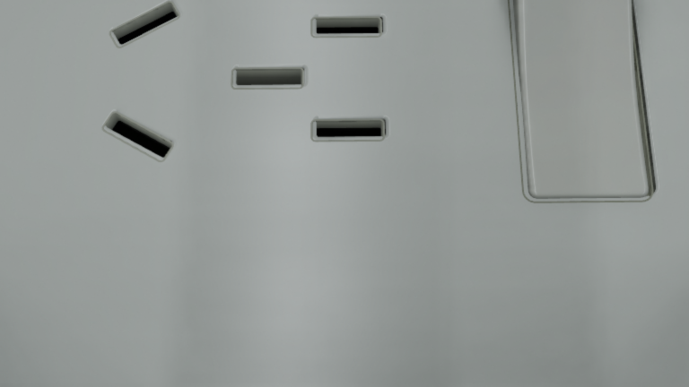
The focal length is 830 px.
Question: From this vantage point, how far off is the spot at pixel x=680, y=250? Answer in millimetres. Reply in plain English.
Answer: Roughly 89 mm from the viewpoint.

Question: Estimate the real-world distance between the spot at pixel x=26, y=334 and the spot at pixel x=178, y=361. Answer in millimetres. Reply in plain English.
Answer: Around 16 mm.

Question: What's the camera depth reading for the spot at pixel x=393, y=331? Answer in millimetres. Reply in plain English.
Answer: About 87 mm from the camera.

